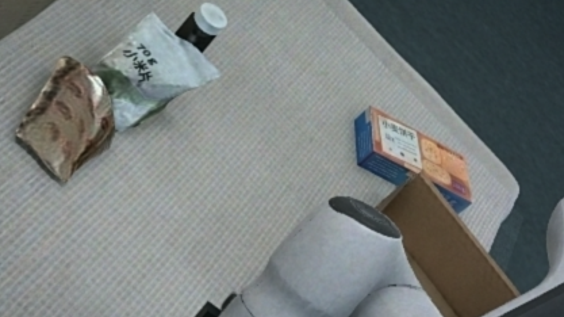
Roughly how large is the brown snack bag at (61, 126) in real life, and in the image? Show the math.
Physical size ~ 11.7 cm
Opposite edges: (36, 152), (103, 84)
Size in the image = sqrt((103 - 36)**2 + (152 - 84)**2) = 95 px
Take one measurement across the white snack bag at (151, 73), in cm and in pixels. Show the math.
Physical size ~ 10.1 cm
Opposite edges: (128, 35), (168, 101)
Size in the image = sqrt((168 - 128)**2 + (101 - 35)**2) = 77 px
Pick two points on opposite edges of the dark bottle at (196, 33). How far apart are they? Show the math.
Physical size ~ 4.2 cm
Opposite edges: (183, 23), (209, 44)
Size in the image = sqrt((209 - 183)**2 + (44 - 23)**2) = 33 px
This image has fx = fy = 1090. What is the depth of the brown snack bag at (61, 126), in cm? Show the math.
Depth = focal length * physical size / size in the image = 1090 * 11.7 / 95 = 134.2 cm
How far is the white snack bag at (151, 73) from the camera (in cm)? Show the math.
Depth = focal length * physical size / size in the image = 1090 * 10.1 / 77 = 143.0 cm
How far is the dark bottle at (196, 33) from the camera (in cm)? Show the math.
Depth = focal length * physical size / size in the image = 1090 * 4.2 / 33 = 138.7 cm
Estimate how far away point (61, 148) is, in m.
1.282
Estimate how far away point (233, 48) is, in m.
1.633
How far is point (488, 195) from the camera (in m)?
1.861
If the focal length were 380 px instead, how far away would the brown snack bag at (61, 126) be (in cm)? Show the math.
Depth = focal length * physical size / size in the image = 380 * 11.7 / 95 = 46.8 cm
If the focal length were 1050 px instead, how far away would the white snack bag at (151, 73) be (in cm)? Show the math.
Depth = focal length * physical size / size in the image = 1050 * 10.1 / 77 = 137.7 cm
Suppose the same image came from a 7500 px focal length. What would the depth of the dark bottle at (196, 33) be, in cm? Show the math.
Depth = focal length * physical size / size in the image = 7500 * 4.2 / 33 = 954.5 cm
